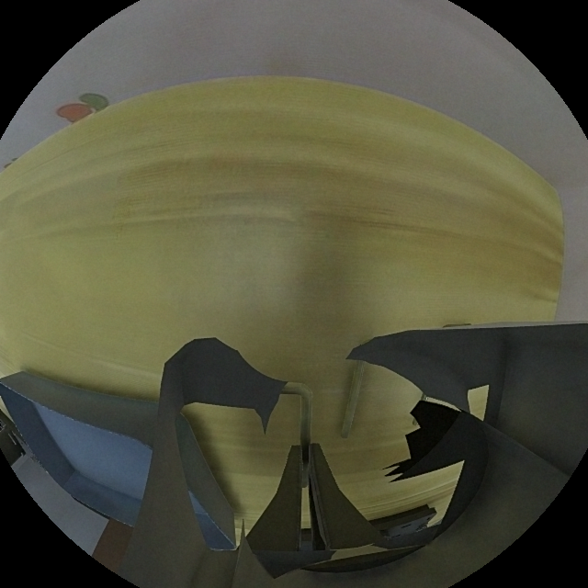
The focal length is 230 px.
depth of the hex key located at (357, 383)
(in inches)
Roughly 4.6 inches.

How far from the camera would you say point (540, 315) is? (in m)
Somewhere near 0.127 meters.

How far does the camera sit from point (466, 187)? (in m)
About 0.104 meters from the camera.

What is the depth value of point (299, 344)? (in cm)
Roughly 11.7 centimeters from the viewpoint.

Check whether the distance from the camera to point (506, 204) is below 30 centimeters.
Yep

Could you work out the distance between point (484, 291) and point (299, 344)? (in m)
Just about 0.130 meters.

